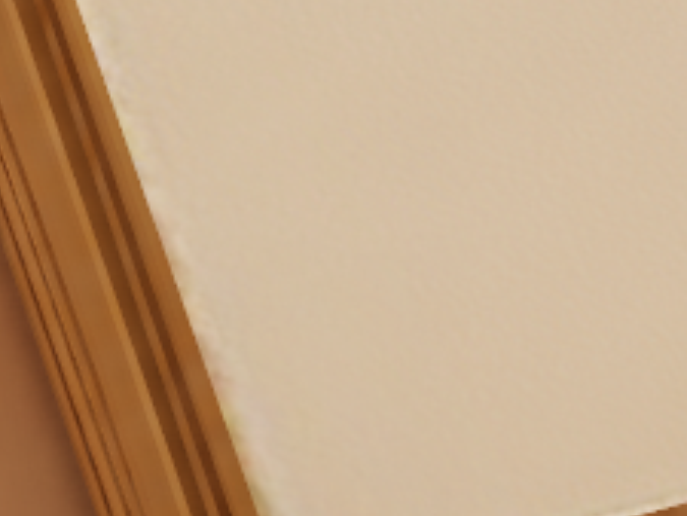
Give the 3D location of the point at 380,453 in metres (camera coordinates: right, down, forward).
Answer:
(0.007, 0.039, 0.527)

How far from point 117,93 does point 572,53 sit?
101 millimetres

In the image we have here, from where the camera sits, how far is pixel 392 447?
528 millimetres

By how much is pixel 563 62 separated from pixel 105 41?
0.329 ft

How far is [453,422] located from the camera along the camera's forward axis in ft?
1.748

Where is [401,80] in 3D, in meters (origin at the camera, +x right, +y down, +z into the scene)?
(0.013, -0.038, 0.576)

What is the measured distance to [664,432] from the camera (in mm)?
537

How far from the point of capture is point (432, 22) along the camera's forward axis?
58.6cm

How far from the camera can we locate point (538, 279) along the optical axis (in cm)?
55.3

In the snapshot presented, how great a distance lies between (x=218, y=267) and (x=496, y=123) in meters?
0.072

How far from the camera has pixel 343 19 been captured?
58.3 centimetres

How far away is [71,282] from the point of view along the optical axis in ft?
2.186

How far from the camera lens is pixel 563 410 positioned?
0.537 meters

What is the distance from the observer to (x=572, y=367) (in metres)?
0.543

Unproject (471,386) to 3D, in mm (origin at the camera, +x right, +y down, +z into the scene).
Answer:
(26, 26, 538)
